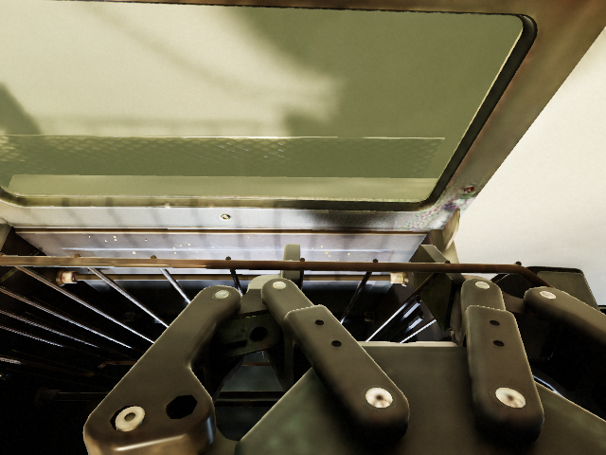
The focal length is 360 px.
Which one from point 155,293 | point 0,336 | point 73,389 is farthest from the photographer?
point 155,293

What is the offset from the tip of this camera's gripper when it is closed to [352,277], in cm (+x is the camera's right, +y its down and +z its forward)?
(2.1, 3.1, 16.4)

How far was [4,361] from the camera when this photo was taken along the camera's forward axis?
0.867ft

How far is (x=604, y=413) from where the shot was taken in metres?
0.10

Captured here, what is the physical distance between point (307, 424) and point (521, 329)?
0.08 m

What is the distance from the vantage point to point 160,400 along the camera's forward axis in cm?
7.4

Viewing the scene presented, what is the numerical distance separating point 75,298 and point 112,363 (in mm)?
240

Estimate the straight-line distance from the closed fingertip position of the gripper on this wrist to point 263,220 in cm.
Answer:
11.2

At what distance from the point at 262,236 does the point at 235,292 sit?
170 millimetres

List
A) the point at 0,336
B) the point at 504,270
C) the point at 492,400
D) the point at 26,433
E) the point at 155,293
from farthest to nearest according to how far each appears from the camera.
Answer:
1. the point at 155,293
2. the point at 26,433
3. the point at 0,336
4. the point at 504,270
5. the point at 492,400

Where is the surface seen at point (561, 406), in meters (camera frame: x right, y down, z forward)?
(0.056, 0.039, 0.077)

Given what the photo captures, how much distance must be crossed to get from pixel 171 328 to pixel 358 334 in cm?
44.7

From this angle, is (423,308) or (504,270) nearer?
(504,270)

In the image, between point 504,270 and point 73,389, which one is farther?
point 73,389

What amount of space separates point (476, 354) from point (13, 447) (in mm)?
353

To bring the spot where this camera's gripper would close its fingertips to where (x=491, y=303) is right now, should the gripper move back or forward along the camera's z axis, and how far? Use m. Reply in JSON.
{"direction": "back", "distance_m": 0.060}

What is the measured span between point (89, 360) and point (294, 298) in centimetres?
36.5

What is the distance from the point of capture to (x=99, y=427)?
6.7 cm

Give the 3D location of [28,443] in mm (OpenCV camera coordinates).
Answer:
(-223, 175, 290)

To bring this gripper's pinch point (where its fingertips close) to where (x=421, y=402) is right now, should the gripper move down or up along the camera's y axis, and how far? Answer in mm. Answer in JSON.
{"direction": "down", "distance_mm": 22}

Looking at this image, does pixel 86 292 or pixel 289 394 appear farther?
pixel 86 292

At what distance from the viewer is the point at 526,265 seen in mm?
530

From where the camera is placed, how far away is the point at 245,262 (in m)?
0.13

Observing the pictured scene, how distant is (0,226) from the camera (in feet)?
0.87

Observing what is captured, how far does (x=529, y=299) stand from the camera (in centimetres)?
11.6

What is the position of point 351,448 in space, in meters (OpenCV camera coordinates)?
(0.009, 0.041, 0.066)

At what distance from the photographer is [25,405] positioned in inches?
11.23
